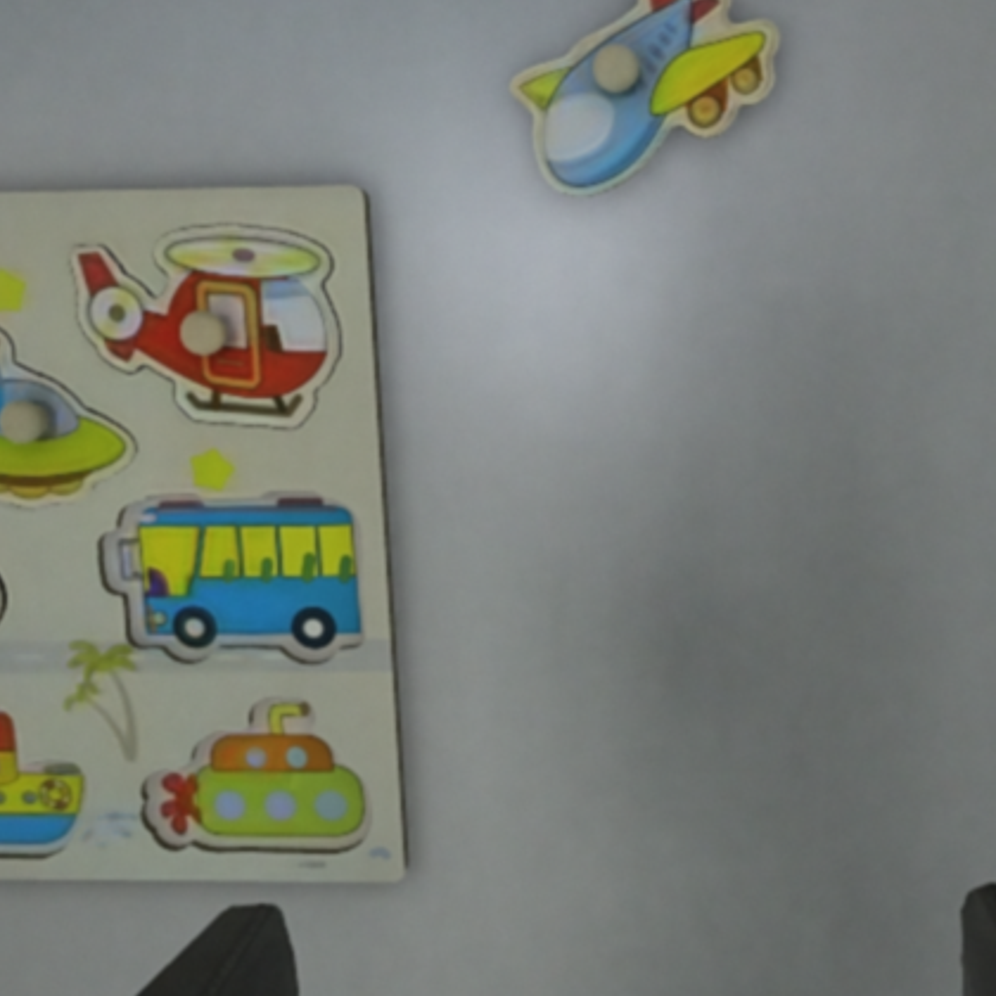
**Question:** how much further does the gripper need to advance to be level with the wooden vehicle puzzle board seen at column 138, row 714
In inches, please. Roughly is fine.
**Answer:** 7 in.

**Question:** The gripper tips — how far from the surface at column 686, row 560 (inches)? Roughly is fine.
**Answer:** 9 in.

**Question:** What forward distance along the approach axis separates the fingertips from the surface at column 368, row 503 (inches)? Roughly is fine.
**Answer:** 8 in.

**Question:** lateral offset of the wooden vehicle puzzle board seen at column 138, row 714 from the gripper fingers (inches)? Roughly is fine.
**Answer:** 6 in to the left.

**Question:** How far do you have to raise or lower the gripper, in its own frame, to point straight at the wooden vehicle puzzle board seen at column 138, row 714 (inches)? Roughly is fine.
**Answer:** 5 in down.

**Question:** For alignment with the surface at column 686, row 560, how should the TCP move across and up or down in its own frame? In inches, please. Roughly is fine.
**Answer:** 1 in to the right and 4 in down.

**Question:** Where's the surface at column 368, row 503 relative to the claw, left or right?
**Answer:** Left.

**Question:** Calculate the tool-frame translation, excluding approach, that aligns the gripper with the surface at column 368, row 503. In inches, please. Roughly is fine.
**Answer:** 3 in to the left and 3 in down.

